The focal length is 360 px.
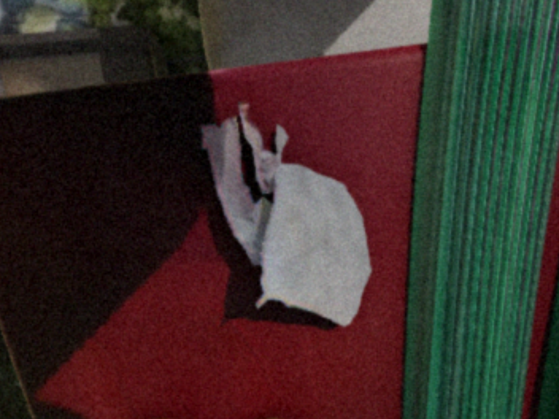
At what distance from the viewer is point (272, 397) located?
0.487 feet

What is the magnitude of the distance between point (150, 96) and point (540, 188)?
14.1 cm

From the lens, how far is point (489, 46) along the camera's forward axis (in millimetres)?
123

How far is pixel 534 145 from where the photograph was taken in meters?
0.125

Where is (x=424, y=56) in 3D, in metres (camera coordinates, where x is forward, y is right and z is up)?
(0.131, 0.049, 0.050)

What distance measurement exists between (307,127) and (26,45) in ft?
2.119

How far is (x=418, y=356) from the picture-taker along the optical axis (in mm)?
138

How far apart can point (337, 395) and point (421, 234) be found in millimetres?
79

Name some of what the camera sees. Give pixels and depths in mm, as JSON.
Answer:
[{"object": "white torn tissue", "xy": [300, 267], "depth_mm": 128}]

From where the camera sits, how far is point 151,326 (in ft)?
0.483

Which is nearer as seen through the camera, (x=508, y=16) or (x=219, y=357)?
(x=508, y=16)

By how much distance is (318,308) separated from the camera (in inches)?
5.06

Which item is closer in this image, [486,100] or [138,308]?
[486,100]

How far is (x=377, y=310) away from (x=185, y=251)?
8.1 cm

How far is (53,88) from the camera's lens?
2.071ft

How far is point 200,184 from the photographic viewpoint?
140 millimetres

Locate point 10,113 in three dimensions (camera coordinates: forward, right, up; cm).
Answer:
(14.0, -9.5, 3.2)

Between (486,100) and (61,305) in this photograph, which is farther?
(61,305)
